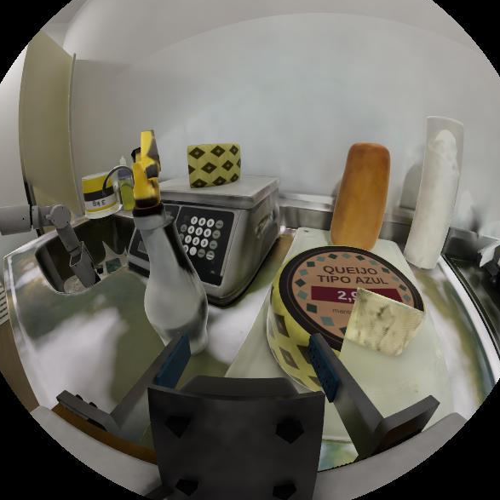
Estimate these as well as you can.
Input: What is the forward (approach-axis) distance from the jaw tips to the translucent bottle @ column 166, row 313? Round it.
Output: Roughly 7 centimeters.
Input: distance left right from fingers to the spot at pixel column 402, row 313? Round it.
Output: It's 17 centimeters to the right.
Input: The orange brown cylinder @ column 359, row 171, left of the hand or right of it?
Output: From what I can see, right.
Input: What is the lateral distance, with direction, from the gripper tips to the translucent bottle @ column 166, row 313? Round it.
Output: That's 9 centimeters to the left.
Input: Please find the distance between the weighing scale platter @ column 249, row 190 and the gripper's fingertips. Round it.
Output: Something like 30 centimeters.
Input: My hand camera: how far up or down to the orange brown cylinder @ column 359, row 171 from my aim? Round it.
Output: You need 21 centimeters up.
